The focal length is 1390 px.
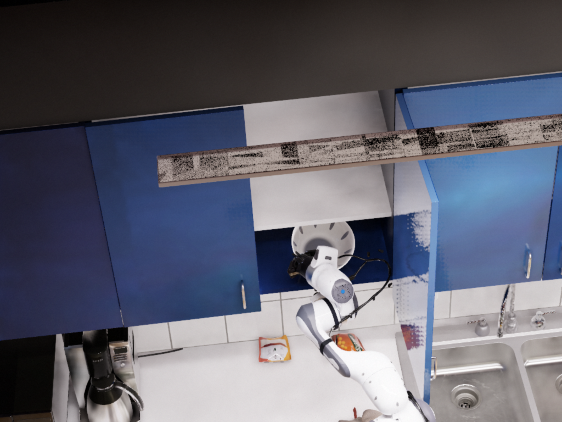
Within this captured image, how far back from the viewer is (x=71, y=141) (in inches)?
149.17

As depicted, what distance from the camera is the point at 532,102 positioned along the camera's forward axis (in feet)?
12.659

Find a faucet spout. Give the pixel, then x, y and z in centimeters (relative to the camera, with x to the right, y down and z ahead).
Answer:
(512, 298), at (81.1, 30.5, 487.4)

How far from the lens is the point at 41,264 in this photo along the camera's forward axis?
13.481 ft

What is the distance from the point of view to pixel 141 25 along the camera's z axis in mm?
3566

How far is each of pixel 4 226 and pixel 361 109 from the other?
110.0cm

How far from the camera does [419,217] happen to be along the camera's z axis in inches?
145.59

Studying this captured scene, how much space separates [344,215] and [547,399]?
4.082 ft

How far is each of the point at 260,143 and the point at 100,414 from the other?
1.212 metres

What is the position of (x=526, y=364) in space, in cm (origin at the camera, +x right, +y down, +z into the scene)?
(88.8, 55.3, 502.9)

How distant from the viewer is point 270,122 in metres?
4.114

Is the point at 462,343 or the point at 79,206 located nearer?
the point at 79,206

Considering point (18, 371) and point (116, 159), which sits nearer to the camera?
point (116, 159)

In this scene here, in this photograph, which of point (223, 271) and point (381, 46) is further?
point (223, 271)

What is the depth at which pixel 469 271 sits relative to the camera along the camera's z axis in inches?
170.22

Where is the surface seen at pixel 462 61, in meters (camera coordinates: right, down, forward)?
(0.490, -0.404, 3.761)

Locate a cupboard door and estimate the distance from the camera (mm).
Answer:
[422,240], 3697 mm

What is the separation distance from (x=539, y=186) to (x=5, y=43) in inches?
62.93

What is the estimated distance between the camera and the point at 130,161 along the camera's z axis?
151.92 inches
